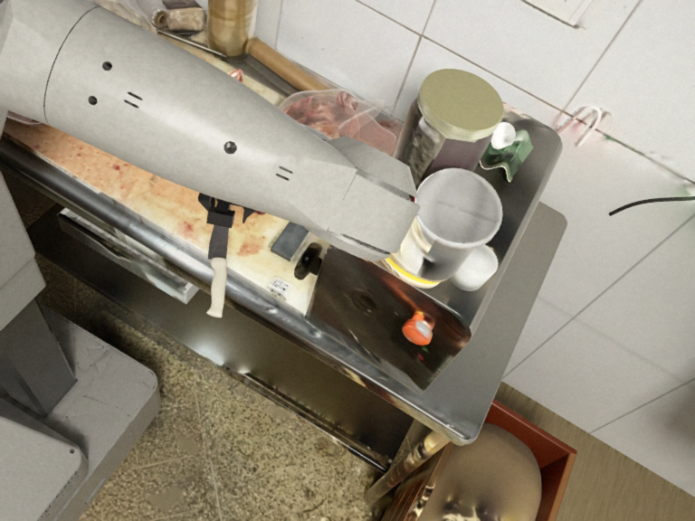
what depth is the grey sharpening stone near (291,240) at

123.0 centimetres.

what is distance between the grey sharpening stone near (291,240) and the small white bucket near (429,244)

49.7 centimetres.

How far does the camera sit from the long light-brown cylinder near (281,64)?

148.3 centimetres.

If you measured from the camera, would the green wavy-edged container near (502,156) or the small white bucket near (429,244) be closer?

The small white bucket.

